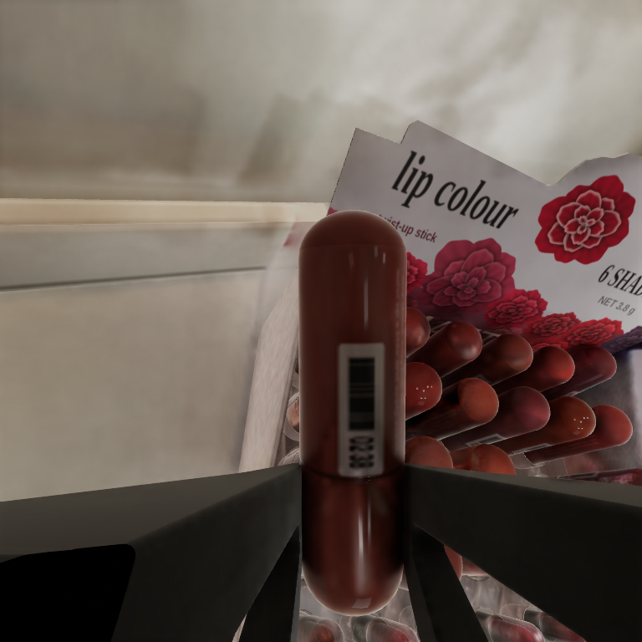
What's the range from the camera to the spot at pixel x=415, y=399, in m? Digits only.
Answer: 0.156
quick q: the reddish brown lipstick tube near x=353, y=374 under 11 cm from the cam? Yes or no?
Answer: Yes
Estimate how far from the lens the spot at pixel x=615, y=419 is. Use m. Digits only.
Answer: 0.193
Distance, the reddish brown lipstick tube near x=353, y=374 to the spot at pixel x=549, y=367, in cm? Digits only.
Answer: 17.9
